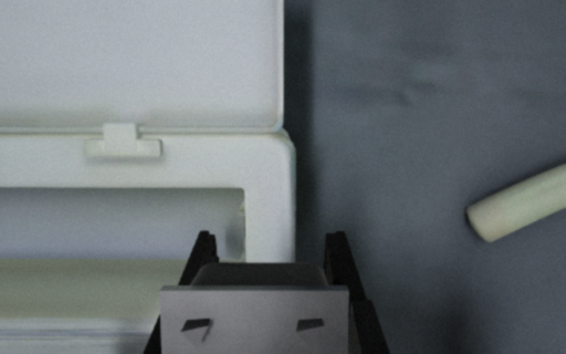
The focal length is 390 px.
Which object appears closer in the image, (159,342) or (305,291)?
(305,291)

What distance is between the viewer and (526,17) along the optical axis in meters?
0.20

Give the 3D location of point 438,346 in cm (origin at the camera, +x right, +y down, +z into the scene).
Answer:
(9.5, 10.4, 23.6)

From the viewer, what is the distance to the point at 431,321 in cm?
23.3

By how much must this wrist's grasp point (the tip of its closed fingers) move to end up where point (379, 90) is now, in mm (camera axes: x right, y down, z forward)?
(56, -74, 57)

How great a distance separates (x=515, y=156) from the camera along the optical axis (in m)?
0.21

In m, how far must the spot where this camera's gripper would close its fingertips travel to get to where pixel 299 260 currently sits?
0.08

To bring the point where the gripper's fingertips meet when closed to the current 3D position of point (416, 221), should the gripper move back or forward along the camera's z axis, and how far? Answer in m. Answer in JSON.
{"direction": "forward", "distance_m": 0.071}

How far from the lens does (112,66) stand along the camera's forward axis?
5.40 inches

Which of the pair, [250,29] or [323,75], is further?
[323,75]

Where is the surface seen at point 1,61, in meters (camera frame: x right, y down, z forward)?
(-0.100, -0.041, 0.137)

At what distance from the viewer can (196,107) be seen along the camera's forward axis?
13.9 cm

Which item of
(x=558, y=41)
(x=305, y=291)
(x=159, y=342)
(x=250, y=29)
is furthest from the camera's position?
(x=558, y=41)

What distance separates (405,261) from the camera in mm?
225

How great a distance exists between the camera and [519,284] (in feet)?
0.75

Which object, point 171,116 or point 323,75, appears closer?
point 171,116

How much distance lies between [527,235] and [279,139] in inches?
6.76

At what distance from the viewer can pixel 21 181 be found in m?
0.14

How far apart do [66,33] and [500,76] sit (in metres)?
0.20

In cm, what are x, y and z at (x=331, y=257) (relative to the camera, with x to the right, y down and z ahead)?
(1.7, 2.8, 13.3)

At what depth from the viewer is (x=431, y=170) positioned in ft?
0.70

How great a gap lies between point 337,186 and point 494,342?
138 millimetres

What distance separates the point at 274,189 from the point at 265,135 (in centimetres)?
2.0

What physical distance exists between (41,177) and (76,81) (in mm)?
37

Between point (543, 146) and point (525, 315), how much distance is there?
0.334ft

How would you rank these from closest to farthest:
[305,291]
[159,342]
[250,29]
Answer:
[305,291]
[159,342]
[250,29]

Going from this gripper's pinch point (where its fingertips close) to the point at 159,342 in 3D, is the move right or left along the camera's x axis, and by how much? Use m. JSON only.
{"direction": "left", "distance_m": 0.027}
